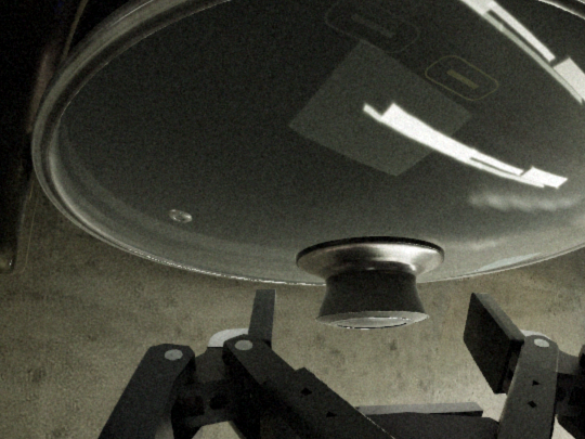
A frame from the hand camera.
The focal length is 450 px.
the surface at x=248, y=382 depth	100 millimeters.
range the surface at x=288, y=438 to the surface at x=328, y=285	83 millimeters.
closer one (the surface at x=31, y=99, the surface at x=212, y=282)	The surface at x=31, y=99.
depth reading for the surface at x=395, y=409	94 millimeters.
